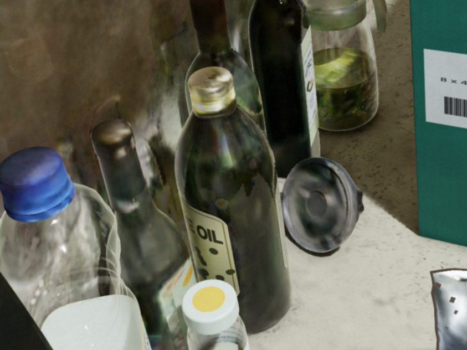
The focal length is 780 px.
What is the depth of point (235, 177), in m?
0.600
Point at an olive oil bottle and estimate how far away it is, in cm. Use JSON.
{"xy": [245, 240], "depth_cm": 63.3}
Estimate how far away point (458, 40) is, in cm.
63.7
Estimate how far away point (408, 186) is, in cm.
84.6
